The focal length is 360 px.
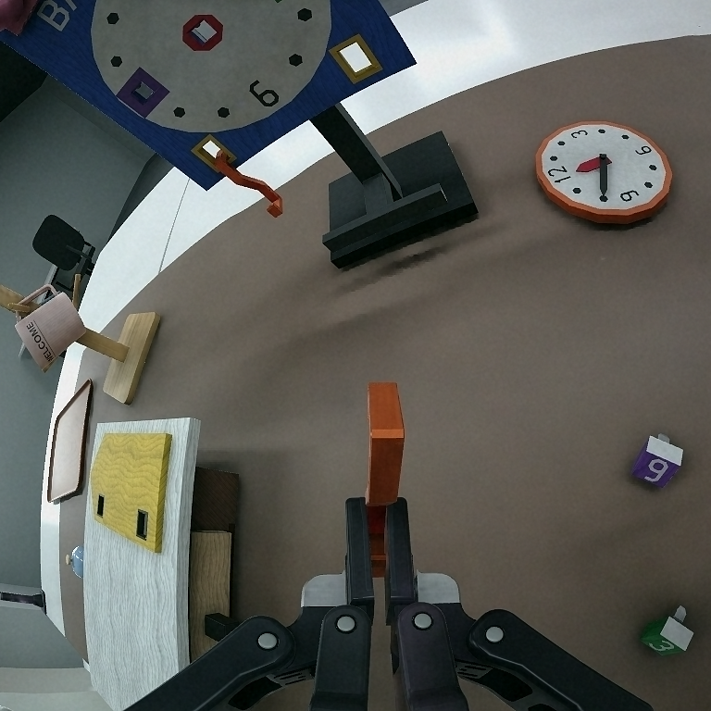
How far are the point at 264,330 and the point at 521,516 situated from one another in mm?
313

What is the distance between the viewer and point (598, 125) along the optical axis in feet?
0.792

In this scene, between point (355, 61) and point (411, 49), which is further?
point (355, 61)

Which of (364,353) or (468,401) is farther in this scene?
(364,353)

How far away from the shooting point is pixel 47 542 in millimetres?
671

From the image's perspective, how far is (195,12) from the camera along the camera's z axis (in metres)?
0.109

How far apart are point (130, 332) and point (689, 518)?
784mm

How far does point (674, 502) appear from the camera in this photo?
147 mm

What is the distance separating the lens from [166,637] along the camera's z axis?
0.205 meters

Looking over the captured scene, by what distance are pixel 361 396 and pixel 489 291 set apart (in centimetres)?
13.5

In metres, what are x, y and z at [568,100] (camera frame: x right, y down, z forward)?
(0.241, -0.288, 0.284)

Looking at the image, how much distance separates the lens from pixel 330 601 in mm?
78

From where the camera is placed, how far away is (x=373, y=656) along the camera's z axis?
0.675ft

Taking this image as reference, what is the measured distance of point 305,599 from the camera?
7.8 cm

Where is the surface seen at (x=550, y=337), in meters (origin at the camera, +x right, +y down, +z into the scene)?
(0.138, -0.013, 0.230)

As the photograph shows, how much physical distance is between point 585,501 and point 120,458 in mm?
403

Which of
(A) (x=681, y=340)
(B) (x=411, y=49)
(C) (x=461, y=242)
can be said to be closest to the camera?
(A) (x=681, y=340)
